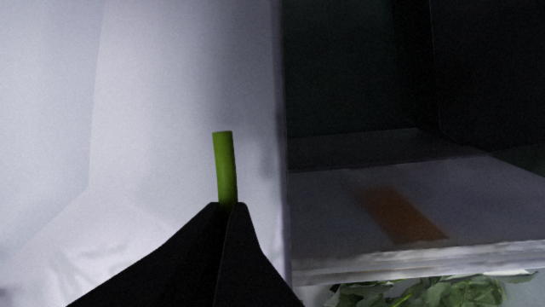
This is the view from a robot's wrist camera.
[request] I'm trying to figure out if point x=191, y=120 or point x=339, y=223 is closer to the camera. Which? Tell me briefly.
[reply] Going with point x=191, y=120.
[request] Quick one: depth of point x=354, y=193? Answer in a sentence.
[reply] It's 526 mm away.
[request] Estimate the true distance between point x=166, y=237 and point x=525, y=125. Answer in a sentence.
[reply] The distance is about 777 mm.
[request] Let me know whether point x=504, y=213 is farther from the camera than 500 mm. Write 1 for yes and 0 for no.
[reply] 0
